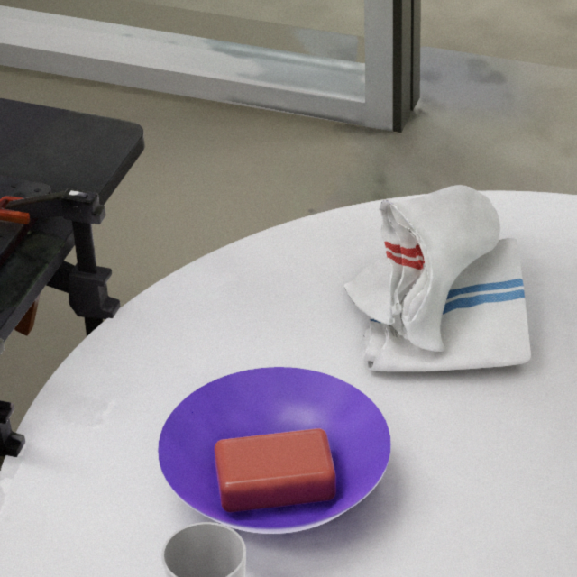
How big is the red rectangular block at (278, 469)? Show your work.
Real size ≈ 10.0 cm
Opposite edges: (217, 477), (333, 463)
Size in pixels = √((333 − 217)² + (477 − 463)²) = 117 px
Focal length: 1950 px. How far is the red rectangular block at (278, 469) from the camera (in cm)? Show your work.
Depth = focal length × real size ÷ size in pixels = 1950 × 10.0 ÷ 117 = 166.7 cm
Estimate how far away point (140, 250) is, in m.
3.186
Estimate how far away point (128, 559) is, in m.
1.646
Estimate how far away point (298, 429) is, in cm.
174.5
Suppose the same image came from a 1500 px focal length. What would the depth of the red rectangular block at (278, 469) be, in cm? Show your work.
Depth = focal length × real size ÷ size in pixels = 1500 × 10.0 ÷ 117 = 128.2 cm
